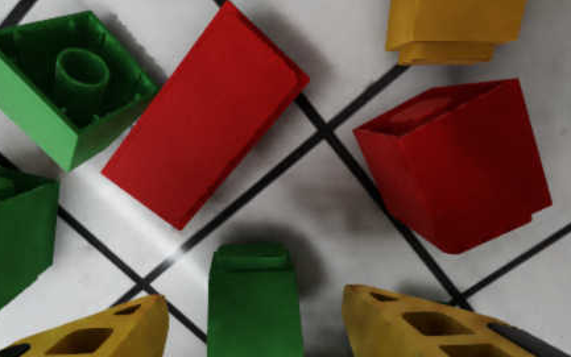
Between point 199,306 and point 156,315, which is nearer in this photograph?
point 156,315

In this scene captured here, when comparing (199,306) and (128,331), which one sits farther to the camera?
(199,306)

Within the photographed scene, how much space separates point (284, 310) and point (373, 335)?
0.031 metres

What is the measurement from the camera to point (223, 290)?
0.092m

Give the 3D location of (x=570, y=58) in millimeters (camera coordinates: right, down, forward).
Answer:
(98, -42, 112)

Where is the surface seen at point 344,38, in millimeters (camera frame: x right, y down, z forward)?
(18, -48, 96)

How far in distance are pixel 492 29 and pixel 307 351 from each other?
0.463 ft

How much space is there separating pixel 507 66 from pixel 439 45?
3.7 centimetres

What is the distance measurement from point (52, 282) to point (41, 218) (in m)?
0.037

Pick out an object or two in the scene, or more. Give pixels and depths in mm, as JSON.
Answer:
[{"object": "red toy brick", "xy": [212, 91], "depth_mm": 70}, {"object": "green toy brick", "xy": [241, 331], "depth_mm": 87}]

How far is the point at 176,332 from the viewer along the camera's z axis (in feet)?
0.379

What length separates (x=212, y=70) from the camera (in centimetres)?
6.9

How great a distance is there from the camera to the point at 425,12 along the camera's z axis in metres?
0.083

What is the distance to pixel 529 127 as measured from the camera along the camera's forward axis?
0.079 meters

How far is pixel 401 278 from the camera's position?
0.413ft

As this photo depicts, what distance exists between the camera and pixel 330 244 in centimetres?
11.6

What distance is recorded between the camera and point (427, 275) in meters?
0.128

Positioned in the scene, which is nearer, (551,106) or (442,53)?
(442,53)
